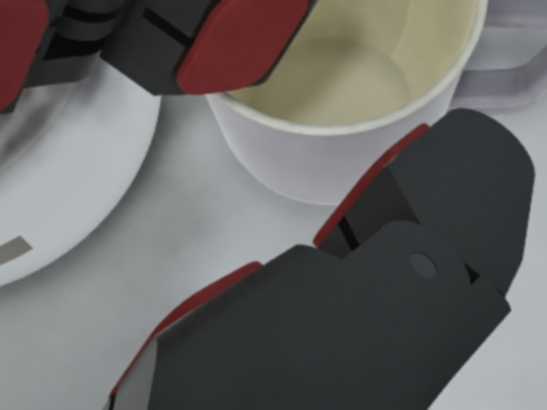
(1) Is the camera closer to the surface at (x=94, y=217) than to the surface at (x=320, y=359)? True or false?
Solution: false
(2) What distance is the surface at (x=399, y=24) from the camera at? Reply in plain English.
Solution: Estimated at 36.3 centimetres.
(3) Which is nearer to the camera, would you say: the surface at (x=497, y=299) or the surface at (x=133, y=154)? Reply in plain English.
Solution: The surface at (x=497, y=299) is closer to the camera.
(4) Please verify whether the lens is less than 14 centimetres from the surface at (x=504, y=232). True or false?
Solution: false
